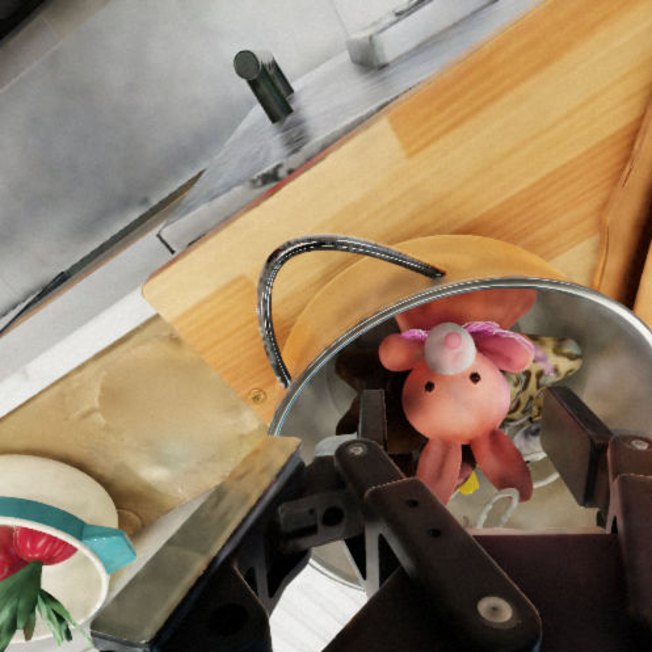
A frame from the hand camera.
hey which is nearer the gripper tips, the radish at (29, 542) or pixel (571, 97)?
pixel (571, 97)
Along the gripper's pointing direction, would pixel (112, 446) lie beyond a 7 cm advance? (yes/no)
Yes
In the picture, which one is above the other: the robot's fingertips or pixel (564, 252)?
Pixel (564, 252) appears above the robot's fingertips in the picture.
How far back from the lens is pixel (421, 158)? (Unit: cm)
The depth is 16.8 cm.
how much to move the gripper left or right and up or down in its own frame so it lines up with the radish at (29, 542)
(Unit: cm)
It's 24.4 cm to the left and 14.4 cm down in the gripper's frame.
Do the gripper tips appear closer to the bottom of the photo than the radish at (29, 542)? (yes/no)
No.
